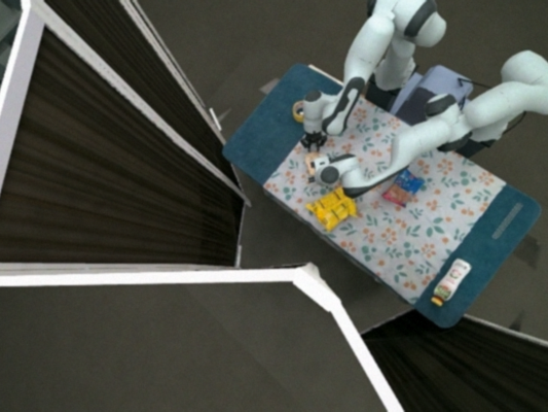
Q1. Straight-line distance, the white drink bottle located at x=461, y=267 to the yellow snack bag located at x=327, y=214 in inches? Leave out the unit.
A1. 23.3

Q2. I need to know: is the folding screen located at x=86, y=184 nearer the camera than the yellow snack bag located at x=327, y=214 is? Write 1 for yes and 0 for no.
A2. 1

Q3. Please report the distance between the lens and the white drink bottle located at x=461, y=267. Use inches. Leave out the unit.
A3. 45.3

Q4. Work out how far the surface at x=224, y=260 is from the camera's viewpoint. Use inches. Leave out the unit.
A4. 64.1

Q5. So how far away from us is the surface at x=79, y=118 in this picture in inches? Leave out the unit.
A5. 22.5

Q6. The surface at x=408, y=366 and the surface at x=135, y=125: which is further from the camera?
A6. surface at x=408, y=366

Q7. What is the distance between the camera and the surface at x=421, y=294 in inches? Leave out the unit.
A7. 47.3

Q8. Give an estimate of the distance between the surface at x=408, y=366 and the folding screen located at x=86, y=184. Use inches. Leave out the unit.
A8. 50.0

